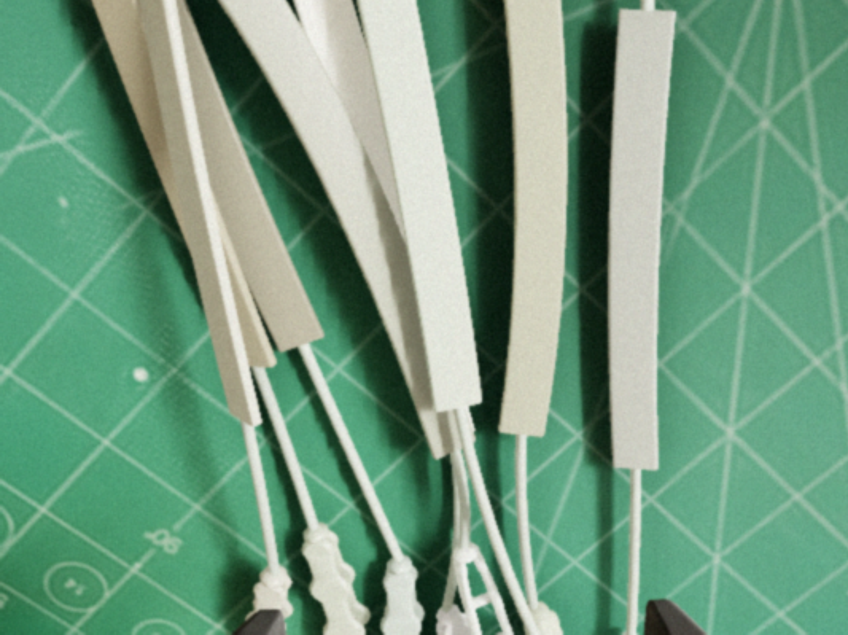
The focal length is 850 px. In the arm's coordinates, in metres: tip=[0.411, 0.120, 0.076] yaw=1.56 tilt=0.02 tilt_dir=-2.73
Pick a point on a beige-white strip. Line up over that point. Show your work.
Beige-white strip: pixel (163, 26)
Going straight down, the gripper lands at: (473, 371)
Offset right in the image ≈ -0.052 m
Offset up in the image ≈ 0.067 m
Image right, in the arm's axes = (cos(yaw), sin(yaw)) = (cos(1.56), sin(1.56)) = (0.011, 1.000)
Image up, in the arm's axes = (-sin(yaw), cos(yaw)) = (-1.000, 0.011)
Move = offset right · image right + offset up · image up = -0.052 · (0.011, 1.000) + 0.067 · (-1.000, 0.011) = (-0.068, -0.051) m
Goal = tip + move = (0.411, 0.120) + (-0.068, -0.051) = (0.343, 0.069) m
Length of the move = √((-0.068)² + (-0.051)²) = 0.085 m
Lined up before the move (within 0.02 m)? 0.085 ≥ 0.02, so no
